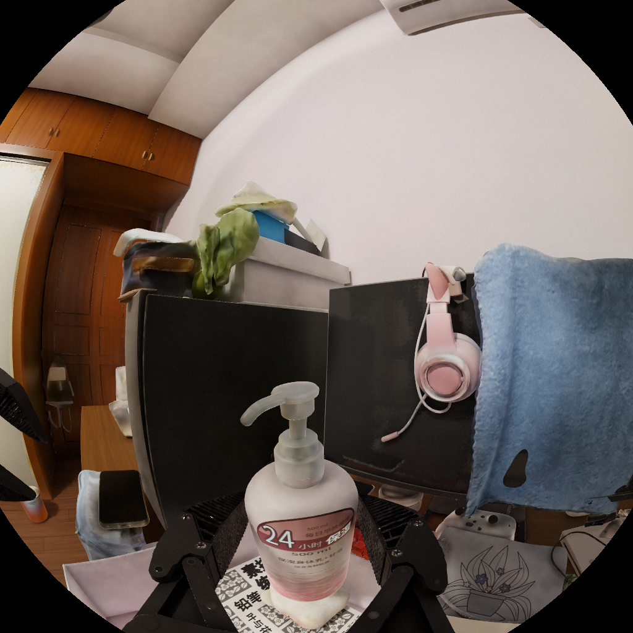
(1) Can you tell how far the white pink pump bottle at 319,548 is from the camera? (Unit: centimeters) Leave out the unit.
Solution: 9.3
(2) Depth estimate for the surface at 168,378, please. (Unit: centimeters) Leave out the unit.
Solution: 27.6
(3) Distance of the pink headset at 451,371 from the lens? (Unit: centimeters) Leave out the unit.
Solution: 26.4
